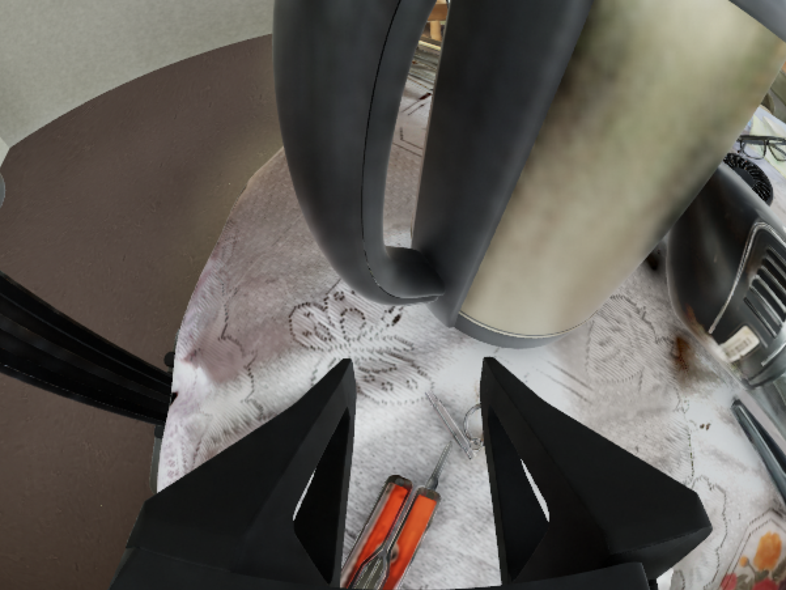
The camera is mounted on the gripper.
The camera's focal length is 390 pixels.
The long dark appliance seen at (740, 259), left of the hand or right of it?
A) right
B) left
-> A
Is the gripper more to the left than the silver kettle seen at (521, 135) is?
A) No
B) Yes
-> B
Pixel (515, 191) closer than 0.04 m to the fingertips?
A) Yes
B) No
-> B
